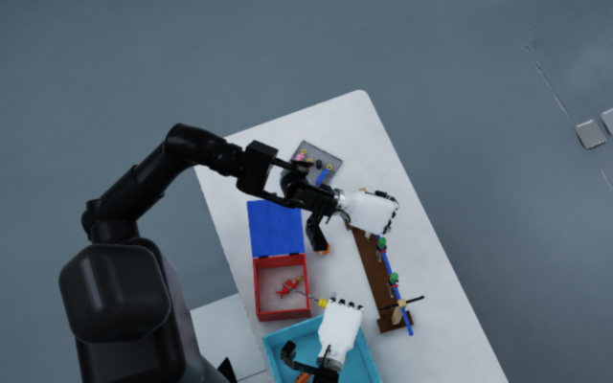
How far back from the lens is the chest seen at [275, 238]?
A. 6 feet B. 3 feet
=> A
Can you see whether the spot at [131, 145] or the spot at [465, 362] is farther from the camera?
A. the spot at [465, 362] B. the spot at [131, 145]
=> B
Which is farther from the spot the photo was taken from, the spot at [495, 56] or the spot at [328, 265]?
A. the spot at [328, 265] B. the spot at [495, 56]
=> B
